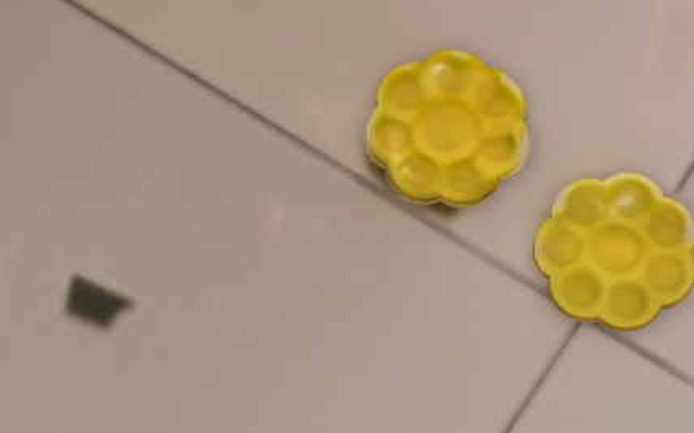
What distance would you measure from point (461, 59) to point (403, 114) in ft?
0.154

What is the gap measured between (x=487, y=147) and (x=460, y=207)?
0.125 feet

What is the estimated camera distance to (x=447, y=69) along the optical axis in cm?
234.5

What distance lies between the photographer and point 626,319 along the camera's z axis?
2.290m

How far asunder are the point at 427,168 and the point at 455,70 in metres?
0.060

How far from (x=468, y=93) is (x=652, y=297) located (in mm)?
157

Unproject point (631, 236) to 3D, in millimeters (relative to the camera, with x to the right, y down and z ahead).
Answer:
(158, 11, 2309)

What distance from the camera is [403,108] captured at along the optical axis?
7.661ft

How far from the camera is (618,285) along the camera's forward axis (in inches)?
90.48

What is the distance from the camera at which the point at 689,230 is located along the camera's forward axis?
230.6 cm

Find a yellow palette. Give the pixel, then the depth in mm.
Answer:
(644, 271), 2299 mm

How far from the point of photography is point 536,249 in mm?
2304

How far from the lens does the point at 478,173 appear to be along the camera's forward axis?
7.628 ft

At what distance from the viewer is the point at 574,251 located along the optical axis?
2.309 m

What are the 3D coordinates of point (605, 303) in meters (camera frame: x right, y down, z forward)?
(0.143, 0.048, 2.293)
